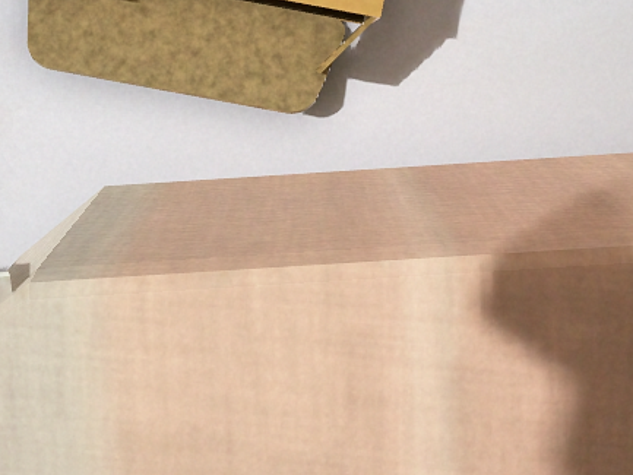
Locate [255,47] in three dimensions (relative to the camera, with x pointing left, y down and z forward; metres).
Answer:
(0.017, -0.052, 0.266)

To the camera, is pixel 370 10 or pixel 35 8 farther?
pixel 35 8

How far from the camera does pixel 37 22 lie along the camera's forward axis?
262 mm

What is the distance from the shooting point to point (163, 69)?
0.261 meters

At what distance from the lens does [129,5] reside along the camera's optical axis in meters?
0.266

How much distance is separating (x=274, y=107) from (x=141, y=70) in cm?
3.7

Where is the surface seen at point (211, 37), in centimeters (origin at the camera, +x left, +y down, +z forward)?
(2.9, -5.4, 26.6)

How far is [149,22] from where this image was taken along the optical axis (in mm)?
265

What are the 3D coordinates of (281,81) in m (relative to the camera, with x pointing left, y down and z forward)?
(0.009, -0.042, 0.264)

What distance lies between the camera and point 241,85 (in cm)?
26.2

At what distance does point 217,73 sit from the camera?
0.262 metres

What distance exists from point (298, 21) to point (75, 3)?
0.200 ft

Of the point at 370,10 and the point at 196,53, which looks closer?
the point at 370,10

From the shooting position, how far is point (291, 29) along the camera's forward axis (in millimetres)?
269

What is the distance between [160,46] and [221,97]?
0.073 ft

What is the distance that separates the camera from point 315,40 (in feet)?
0.881

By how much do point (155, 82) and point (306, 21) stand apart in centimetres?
4.5

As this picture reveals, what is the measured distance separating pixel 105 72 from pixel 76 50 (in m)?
0.010

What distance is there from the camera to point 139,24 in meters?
0.265

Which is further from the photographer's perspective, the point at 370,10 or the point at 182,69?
the point at 182,69
